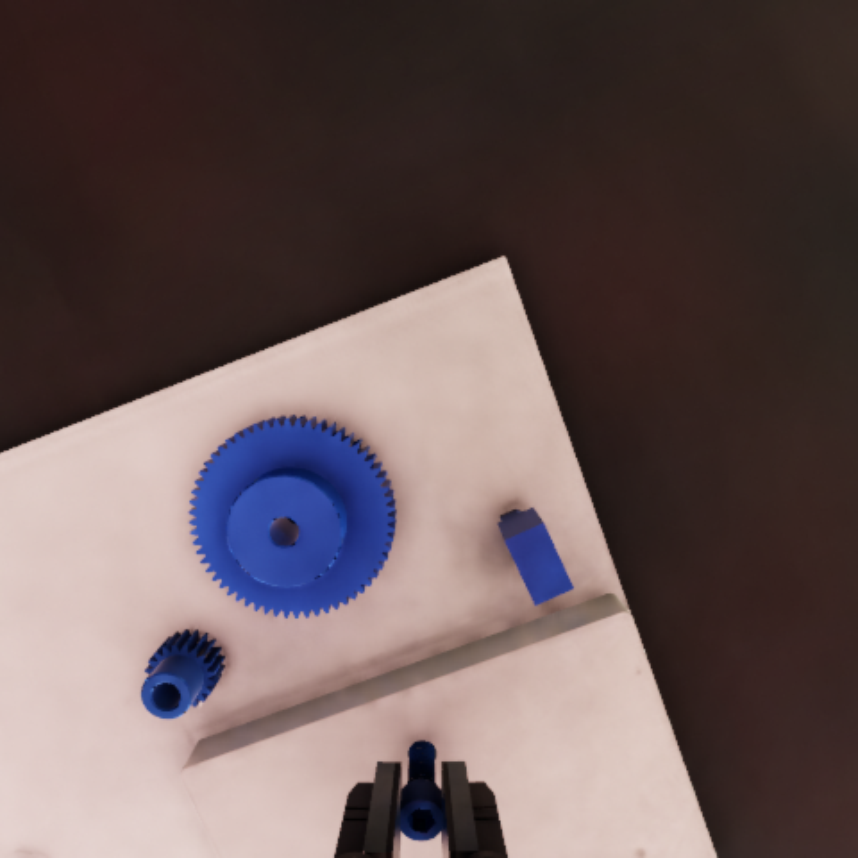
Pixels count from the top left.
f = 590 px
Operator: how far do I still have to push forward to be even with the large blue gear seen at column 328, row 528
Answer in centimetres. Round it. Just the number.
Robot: 1
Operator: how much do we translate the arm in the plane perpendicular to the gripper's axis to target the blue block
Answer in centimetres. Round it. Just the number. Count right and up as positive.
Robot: [3, 6]
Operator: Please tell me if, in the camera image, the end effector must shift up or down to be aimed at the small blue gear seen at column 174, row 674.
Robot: up
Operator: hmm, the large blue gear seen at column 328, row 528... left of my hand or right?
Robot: left
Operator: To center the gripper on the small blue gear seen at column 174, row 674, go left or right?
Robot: left
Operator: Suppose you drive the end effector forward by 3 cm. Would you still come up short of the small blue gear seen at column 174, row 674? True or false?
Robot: false
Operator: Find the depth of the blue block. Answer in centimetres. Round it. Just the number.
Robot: 16
